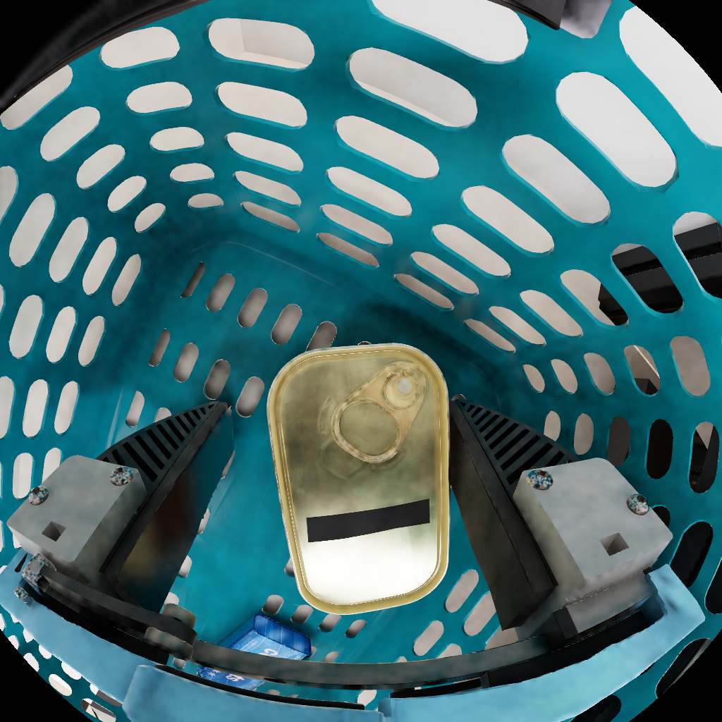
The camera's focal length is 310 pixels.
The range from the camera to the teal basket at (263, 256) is 13 centimeters.
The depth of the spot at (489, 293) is 10 centimeters.
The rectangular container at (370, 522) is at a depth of 9 centimeters.
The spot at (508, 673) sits 3 centimeters from the camera.
